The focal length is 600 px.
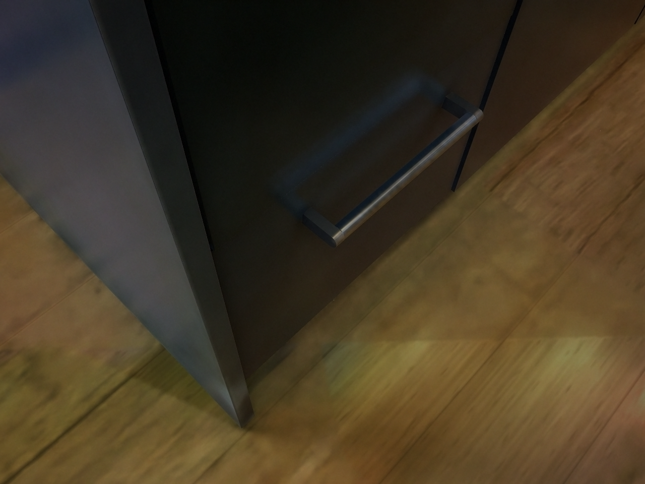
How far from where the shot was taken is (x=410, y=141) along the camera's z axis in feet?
1.621

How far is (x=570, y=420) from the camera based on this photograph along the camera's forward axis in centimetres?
65.4

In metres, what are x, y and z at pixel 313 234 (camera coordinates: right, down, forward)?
(-0.007, -0.006, 0.464)

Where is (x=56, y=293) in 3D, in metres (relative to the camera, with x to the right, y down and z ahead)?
(-0.319, 0.061, 0.720)

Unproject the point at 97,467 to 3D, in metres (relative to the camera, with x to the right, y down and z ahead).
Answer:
(-0.232, 0.232, 0.617)

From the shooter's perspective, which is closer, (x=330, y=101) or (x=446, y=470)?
(x=330, y=101)

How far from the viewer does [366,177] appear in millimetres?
471

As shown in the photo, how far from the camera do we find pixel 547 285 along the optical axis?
741 millimetres

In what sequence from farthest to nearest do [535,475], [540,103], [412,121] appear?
1. [540,103]
2. [535,475]
3. [412,121]

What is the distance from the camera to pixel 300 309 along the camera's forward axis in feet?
1.813

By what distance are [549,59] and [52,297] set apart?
625mm

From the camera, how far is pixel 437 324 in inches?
27.94

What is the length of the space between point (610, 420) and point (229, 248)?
1.648ft

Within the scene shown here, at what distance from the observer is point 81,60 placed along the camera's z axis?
0.239m

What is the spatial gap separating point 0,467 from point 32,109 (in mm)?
424

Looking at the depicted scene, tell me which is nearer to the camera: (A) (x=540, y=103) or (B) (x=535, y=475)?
(B) (x=535, y=475)

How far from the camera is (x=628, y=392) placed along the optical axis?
0.671m

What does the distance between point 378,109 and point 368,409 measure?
0.368 metres

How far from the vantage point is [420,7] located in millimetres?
363

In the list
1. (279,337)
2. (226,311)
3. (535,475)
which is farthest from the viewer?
(535,475)

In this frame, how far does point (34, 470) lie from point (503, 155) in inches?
27.39

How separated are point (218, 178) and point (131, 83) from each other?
9.4 centimetres

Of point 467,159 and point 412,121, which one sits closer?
point 412,121
